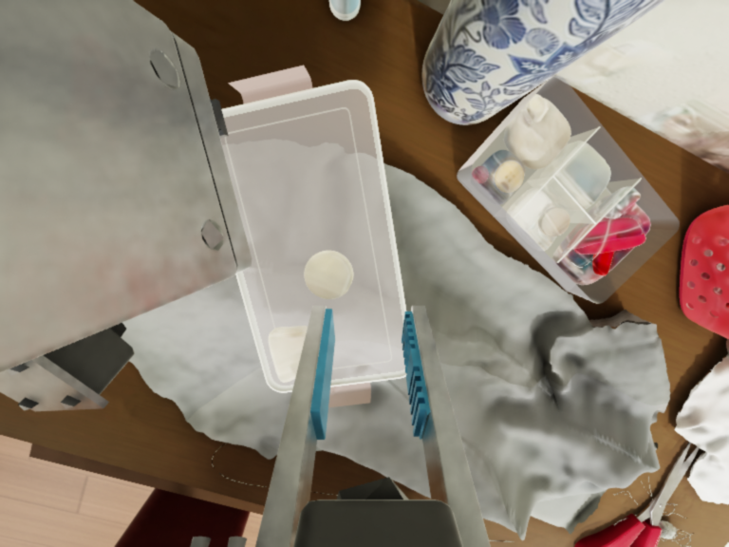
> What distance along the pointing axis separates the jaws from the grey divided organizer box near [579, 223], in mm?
~127 mm
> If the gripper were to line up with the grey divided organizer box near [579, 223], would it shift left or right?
right
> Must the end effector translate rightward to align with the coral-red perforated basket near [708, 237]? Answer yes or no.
yes
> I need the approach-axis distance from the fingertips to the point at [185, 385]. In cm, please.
~5.3 cm
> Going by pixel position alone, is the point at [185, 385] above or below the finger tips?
below
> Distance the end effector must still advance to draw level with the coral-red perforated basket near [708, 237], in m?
~0.124 m
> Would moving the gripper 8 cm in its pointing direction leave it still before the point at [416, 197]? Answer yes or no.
yes
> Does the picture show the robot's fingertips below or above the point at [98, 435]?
above
